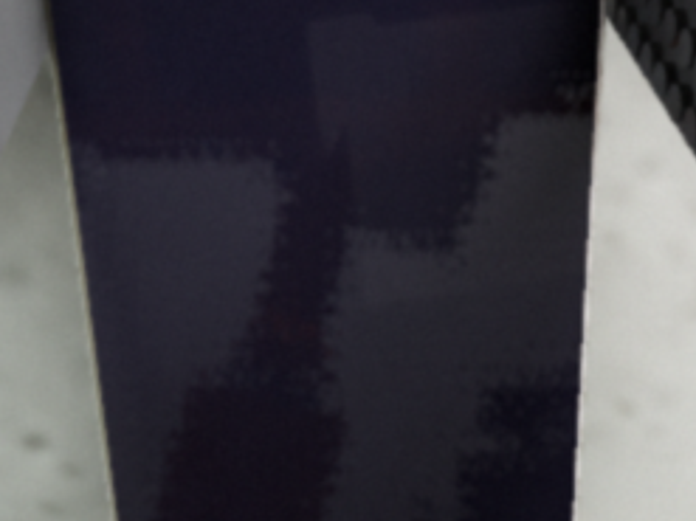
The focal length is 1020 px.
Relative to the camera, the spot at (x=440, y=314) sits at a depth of 4.3 inches.
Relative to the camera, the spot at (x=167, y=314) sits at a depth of 4.2 inches.
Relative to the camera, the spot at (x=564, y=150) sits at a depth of 4.1 inches.
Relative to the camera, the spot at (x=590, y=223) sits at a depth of 4.3 inches.
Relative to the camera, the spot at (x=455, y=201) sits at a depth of 4.2 inches.
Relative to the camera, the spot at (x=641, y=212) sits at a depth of 5.7 inches.
